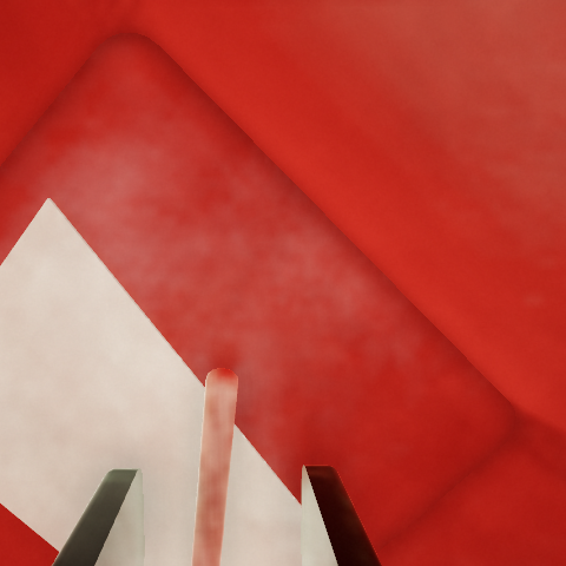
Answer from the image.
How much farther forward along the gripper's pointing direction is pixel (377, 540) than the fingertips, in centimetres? Approximately 0.7 centimetres.
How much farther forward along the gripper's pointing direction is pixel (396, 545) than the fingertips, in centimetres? Approximately 0.6 centimetres.
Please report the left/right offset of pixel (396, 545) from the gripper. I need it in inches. 1.5 inches to the right.
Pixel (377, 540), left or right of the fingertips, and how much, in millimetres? 34 millimetres to the right.
